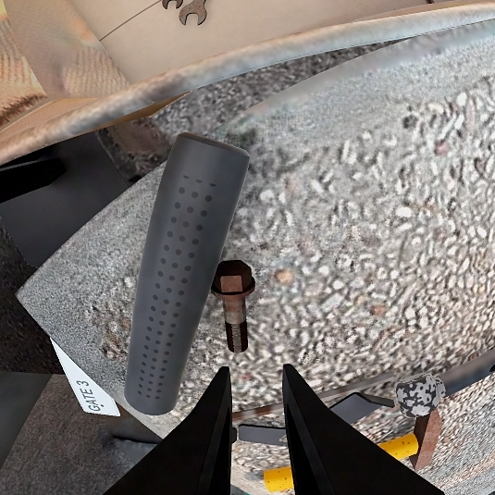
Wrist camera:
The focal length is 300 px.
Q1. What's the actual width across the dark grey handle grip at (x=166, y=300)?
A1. approximately 1.1 in

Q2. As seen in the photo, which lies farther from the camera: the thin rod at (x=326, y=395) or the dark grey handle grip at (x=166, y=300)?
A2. the thin rod

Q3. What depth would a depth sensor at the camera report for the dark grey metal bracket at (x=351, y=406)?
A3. approximately 6.7 in

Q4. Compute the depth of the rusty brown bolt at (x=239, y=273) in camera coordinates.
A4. approximately 4.6 in

